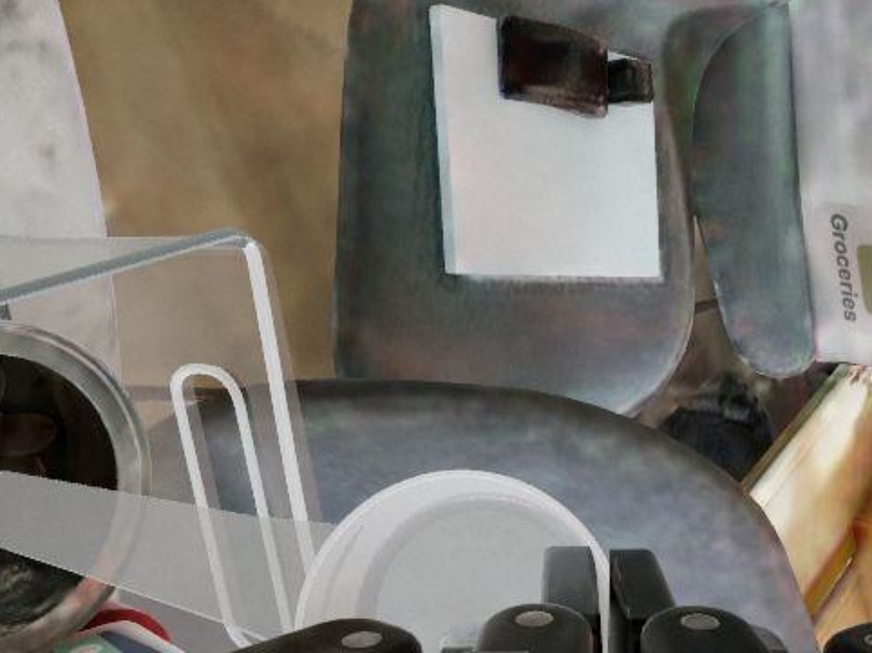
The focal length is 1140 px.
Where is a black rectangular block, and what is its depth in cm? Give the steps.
Pixel: (547, 58)
Endpoints: (543, 104), (562, 25)
Span in the image = sqrt((562 - 543)^2 + (104 - 25)^2) = 81 px
Physical span: about 6.5 cm
Depth = focal length * physical span / span in the image = 1140 * 6.5 / 81 = 91.5 cm
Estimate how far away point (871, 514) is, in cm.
153.7
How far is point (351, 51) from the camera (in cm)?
80.8
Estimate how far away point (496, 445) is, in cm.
60.8
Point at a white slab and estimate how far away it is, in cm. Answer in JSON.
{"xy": [552, 212], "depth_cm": 95.8}
